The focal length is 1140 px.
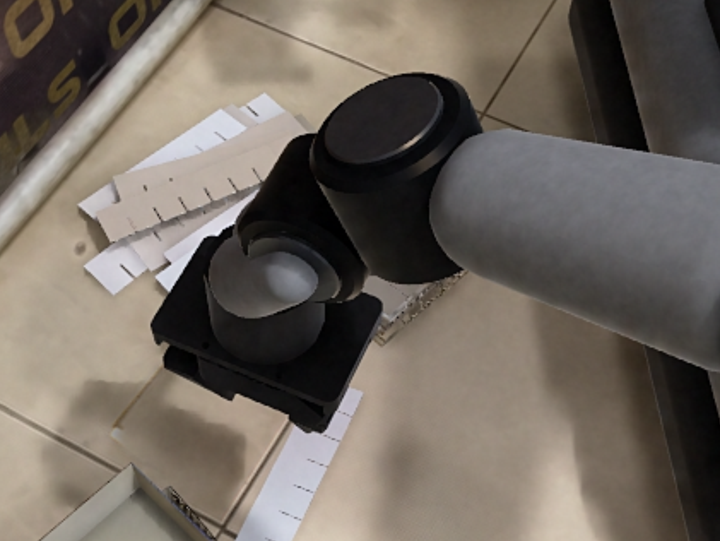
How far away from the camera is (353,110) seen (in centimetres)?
42.6

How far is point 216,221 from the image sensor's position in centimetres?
85.8

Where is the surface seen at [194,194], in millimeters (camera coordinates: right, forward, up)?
(-124, 853, 57)

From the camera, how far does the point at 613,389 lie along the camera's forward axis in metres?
0.80

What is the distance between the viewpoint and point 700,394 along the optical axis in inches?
27.03

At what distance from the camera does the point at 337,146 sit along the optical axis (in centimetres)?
41.5

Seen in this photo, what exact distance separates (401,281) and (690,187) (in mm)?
132

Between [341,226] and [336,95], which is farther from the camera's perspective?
[336,95]

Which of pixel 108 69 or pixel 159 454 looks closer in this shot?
pixel 159 454

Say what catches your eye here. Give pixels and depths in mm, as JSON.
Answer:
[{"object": "slotted strip", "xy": [238, 173], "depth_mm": 866}]

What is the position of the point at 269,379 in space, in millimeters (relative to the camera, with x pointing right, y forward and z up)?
(-44, 550, -52)

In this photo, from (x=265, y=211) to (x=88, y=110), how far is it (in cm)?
50.2

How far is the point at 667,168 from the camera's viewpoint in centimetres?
34.7

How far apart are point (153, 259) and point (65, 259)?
67 millimetres

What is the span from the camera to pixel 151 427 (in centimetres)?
77.5

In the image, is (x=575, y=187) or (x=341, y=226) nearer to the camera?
(x=575, y=187)

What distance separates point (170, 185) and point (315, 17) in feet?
0.76

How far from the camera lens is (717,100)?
70.3 centimetres
